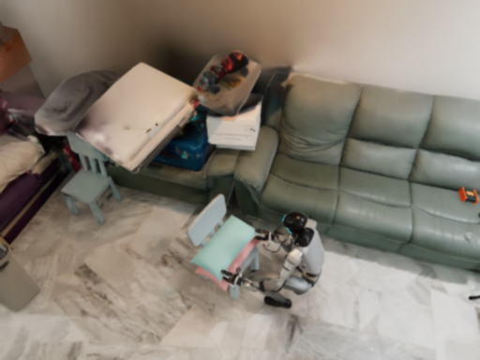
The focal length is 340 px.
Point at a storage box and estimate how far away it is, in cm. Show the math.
Location: (243, 117)
Endpoints: (198, 98), (261, 104)
Size in pixels = √((261 - 198)² + (104 - 98)²) = 63 px
Physical size ≈ 47.8 cm
Depth = focal length · physical size / size in pixels = 340 · 47.8 / 63 = 258.0 cm
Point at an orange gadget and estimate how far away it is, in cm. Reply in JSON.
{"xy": [462, 194], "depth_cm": 261.5}
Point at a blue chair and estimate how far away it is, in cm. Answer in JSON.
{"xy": [210, 217], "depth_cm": 231.5}
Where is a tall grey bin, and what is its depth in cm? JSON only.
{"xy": [16, 288], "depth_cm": 231.8}
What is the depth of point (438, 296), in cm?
256.3
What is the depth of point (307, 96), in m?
2.679
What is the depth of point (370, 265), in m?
2.721
